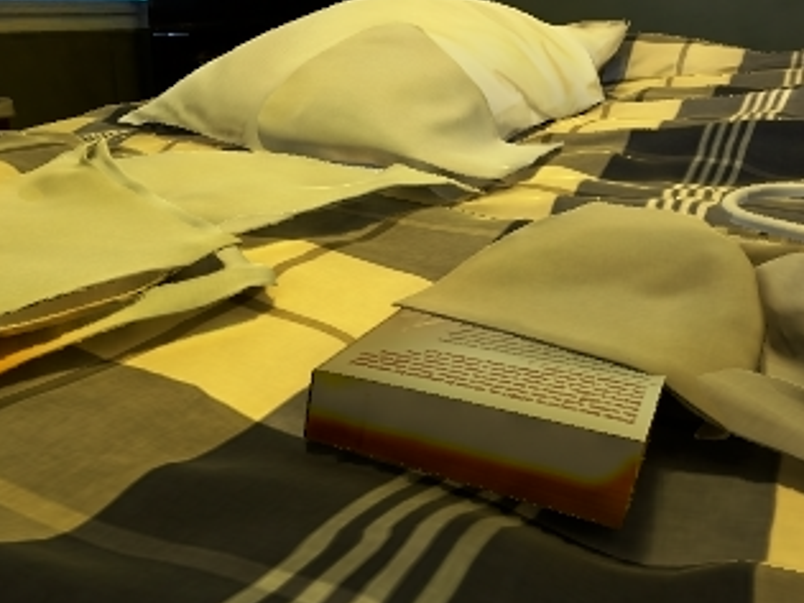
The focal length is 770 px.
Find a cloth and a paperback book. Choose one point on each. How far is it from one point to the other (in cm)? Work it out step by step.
Cloth: pixel (39, 246), depth ≈ 38.1 cm
Paperback book: pixel (458, 379), depth ≈ 24.5 cm
Difference across the image ≈ 19.5 cm
Depth difference = 38.1 - 24.5 = 13.6 cm
Total distance = sqrt(difference across the image^2 + depth difference^2) = sqrt(19.5^2 + 13.6^2) = 23.8 cm
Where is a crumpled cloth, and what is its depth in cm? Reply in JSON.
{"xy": [654, 284], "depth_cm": 30.2}
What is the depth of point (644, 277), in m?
0.307
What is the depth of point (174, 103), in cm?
79.1
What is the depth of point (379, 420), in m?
0.247
